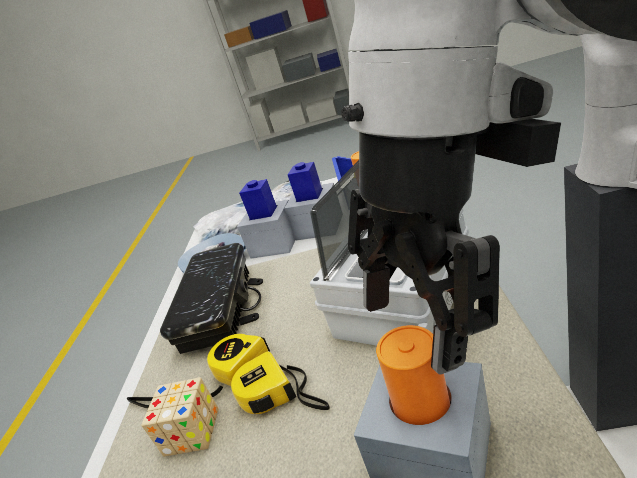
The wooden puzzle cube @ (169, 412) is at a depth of forty-nine centimetres.
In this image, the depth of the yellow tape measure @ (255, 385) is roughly fifty-two centimetres.
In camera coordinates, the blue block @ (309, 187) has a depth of ninety-three centimetres.
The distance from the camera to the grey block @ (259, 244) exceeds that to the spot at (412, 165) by sixty-seven centimetres.
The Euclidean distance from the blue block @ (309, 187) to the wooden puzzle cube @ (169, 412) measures fifty-five centimetres.
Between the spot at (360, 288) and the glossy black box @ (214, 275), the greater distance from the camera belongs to the glossy black box @ (214, 275).
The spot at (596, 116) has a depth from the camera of seventy-nine centimetres.
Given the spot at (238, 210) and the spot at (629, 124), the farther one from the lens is the spot at (238, 210).
